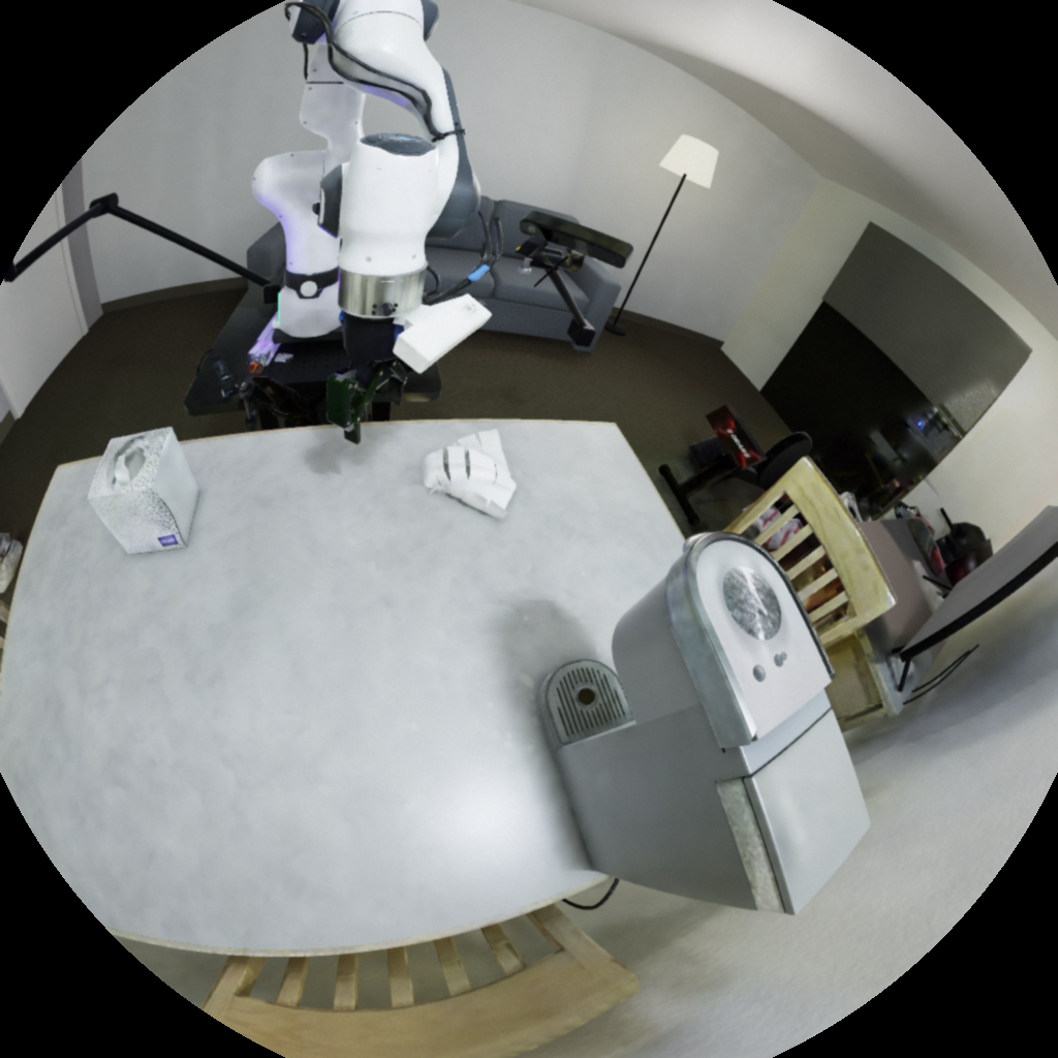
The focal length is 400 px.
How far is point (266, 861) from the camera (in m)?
0.251
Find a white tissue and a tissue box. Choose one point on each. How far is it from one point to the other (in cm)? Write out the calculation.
White tissue: at (493, 464), depth ≈ 60.7 cm
Tissue box: at (137, 509), depth ≈ 32.8 cm
Offset across the image ≈ 43.5 cm
Depth offset = 60.7 − 32.8 = 27.9 cm
Distance = √(offset across the image² + depth offset²) = √(43.5² + 27.9²) = 51.7 cm
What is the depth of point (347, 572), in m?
0.483
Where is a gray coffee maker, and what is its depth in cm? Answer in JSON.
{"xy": [723, 725], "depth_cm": 19.2}
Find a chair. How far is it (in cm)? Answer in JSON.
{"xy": [828, 505], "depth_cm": 76.8}
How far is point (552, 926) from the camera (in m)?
0.290
